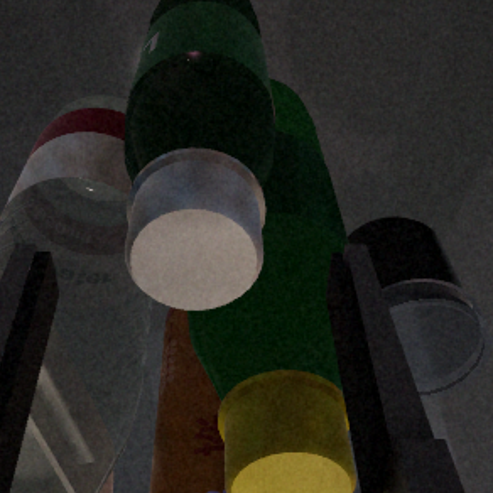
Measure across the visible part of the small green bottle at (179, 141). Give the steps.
Physical span: about 4.0 cm
Edges: (125, 141), (274, 141)
Span in pixels = 274 - 125 = 149 px
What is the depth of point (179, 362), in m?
0.320
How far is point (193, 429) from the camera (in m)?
0.280
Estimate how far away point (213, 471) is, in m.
0.260
